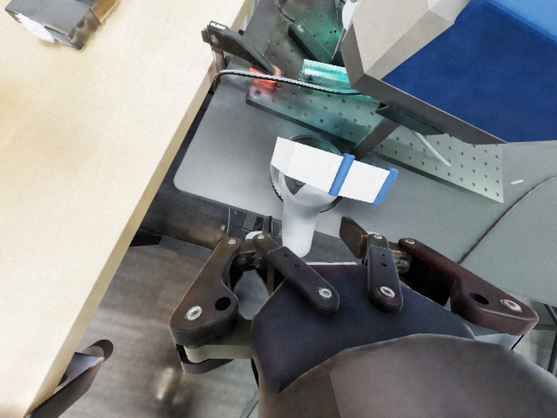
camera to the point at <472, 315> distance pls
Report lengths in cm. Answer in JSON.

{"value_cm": 6.7}

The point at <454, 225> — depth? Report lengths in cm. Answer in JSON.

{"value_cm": 26.5}

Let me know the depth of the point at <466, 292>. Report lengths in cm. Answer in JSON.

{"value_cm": 7.1}

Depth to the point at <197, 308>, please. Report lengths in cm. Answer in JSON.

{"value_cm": 6.0}

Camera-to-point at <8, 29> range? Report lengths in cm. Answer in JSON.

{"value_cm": 20.7}

